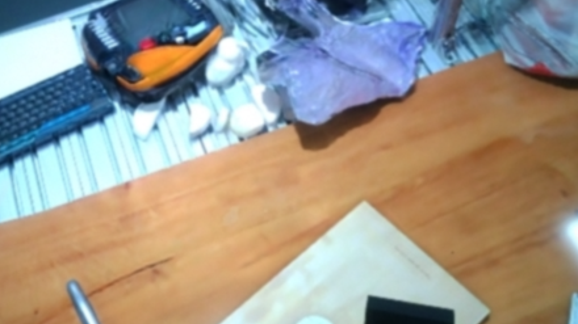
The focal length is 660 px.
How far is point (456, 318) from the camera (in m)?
0.939
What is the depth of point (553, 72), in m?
1.106
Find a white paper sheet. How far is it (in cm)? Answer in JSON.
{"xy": [4, 63], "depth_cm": 133.7}
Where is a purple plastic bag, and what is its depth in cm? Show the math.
Pixel: (317, 60)
Edge pixels: (321, 123), (348, 21)
Size in pixels = √((348 − 321)² + (123 − 21)²) = 106 px
Actual size ≈ 17.1 cm
Distance from the camera = focal length × actual size ÷ size in pixels = 660 × 17.1 ÷ 106 = 106.5 cm
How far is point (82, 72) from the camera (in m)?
1.274
